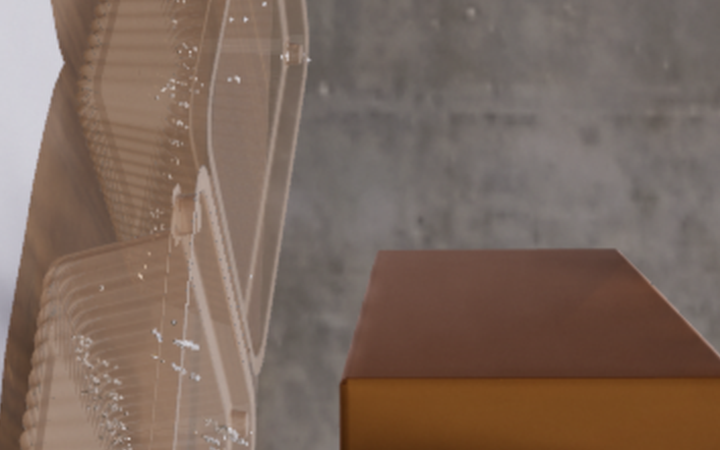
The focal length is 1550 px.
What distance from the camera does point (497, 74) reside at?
943 millimetres

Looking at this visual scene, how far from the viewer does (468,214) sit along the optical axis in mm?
910

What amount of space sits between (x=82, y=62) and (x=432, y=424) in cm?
30.0

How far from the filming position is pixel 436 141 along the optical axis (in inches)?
36.55

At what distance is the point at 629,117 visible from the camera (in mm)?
929

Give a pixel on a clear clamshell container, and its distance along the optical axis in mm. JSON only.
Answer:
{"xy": [230, 31], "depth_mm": 546}

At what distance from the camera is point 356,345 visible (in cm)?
16.5

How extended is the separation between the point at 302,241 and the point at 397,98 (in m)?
0.108

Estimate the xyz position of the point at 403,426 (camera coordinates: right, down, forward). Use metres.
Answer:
(0.004, 0.019, 0.148)

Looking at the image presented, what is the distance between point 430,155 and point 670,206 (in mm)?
145

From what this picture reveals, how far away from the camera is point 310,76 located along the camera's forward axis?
948 mm

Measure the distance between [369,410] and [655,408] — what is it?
0.027 meters

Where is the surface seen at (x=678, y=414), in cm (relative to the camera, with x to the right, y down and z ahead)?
(3.0, 1.8, 14.6)

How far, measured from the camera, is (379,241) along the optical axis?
35.67 inches

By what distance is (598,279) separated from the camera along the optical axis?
0.688 ft
